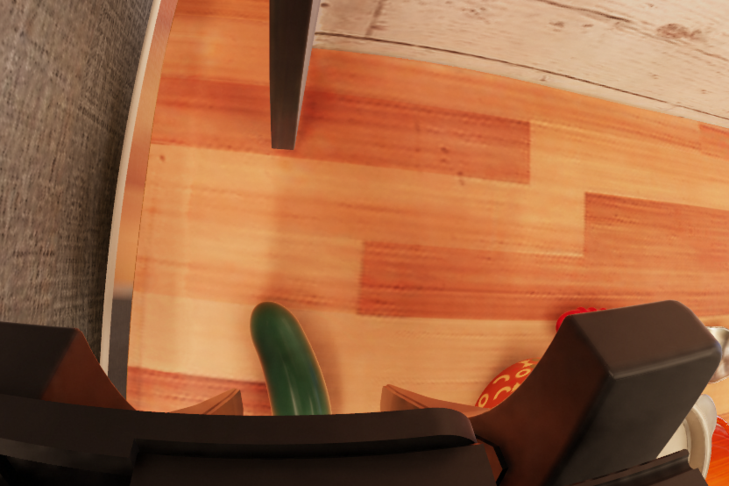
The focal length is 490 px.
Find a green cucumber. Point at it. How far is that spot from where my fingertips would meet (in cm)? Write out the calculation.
Where the fingertips would meet: pixel (311, 397), depth: about 15.1 cm
Green cucumber: pixel (277, 331), depth: about 16.8 cm
Forward = object depth - fingertip depth = 16.8 - 15.1 = 1.7 cm
Right of the fingertips: about -1.2 cm
Down from the fingertips: about -1.8 cm
Straight-line distance = sqrt(forward^2 + right^2 + down^2) = sqrt(1.7^2 + (-1.2)^2 + (-1.8)^2) = 2.8 cm
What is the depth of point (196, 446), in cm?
3.5
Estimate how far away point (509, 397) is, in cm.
6.4
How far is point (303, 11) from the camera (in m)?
0.10
